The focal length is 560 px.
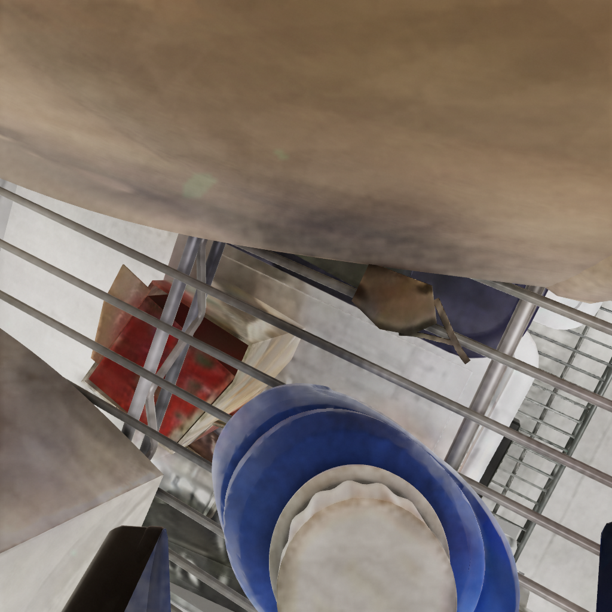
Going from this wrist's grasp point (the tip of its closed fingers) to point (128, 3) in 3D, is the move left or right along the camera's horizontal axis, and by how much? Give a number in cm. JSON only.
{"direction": "left", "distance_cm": 2.4}

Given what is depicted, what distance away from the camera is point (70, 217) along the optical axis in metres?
1.118

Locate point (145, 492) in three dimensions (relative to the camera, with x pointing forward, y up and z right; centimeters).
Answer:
(20.0, -6.6, -5.7)

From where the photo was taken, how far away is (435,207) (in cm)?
7.8

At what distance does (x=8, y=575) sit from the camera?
0.487ft

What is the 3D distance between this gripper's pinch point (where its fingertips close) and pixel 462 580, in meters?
0.014

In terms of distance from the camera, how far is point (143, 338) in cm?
53.7

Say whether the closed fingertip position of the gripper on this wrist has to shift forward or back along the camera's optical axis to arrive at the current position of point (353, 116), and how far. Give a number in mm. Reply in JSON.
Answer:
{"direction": "back", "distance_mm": 30}

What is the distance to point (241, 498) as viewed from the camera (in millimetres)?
91

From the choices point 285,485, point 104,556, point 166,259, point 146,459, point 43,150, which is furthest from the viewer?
point 166,259

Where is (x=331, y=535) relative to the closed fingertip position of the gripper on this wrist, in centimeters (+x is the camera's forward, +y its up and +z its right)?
(-1.9, 1.2, -0.8)

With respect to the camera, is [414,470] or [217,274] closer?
[414,470]

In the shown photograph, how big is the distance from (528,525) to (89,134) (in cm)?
78.9

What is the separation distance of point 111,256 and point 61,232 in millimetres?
130

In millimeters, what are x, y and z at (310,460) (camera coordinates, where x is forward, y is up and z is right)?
(87, -24, 1)

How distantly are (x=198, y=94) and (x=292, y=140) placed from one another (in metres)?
0.012

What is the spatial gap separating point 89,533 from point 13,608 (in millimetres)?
28

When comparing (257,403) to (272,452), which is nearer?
(272,452)

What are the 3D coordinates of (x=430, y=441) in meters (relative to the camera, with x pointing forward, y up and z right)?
(0.589, -0.142, 0.130)

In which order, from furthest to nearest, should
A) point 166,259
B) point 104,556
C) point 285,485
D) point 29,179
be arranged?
1. point 166,259
2. point 29,179
3. point 285,485
4. point 104,556

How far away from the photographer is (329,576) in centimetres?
6.0

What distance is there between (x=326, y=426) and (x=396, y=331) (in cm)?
8.5

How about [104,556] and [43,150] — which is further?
[43,150]

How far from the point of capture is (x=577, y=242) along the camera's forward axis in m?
0.077

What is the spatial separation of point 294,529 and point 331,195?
50 millimetres

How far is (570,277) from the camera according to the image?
0.400ft

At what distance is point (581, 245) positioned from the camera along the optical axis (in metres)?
0.078
